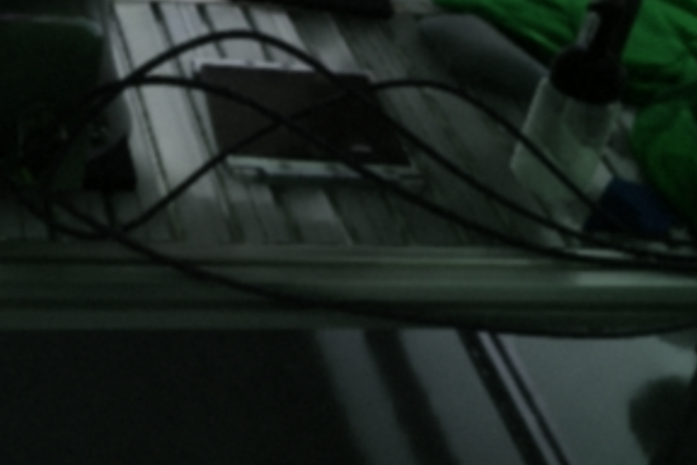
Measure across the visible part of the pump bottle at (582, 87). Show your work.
True span: about 5.8 cm
Opposite edges: (549, 74), (619, 102)
Apparent span = sqrt((619 - 549)^2 + (102 - 74)^2) = 75 px
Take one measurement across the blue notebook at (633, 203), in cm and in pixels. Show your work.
True span: about 6.1 cm
Opposite edges: (605, 189), (675, 224)
Apparent span = sqrt((675 - 605)^2 + (224 - 189)^2) = 78 px
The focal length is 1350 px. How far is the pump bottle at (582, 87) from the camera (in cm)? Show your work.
Distance = focal length * true span / apparent span = 1350 * 5.8 / 75 = 104.4 cm
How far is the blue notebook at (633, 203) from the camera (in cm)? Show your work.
Distance = focal length * true span / apparent span = 1350 * 6.1 / 78 = 105.6 cm
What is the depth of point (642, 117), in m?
1.175
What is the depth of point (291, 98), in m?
1.142
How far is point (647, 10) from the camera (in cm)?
131.3
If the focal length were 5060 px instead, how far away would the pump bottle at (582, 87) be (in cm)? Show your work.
Distance = focal length * true span / apparent span = 5060 * 5.8 / 75 = 391.3 cm
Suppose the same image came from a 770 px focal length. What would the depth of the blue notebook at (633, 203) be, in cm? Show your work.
Distance = focal length * true span / apparent span = 770 * 6.1 / 78 = 60.2 cm
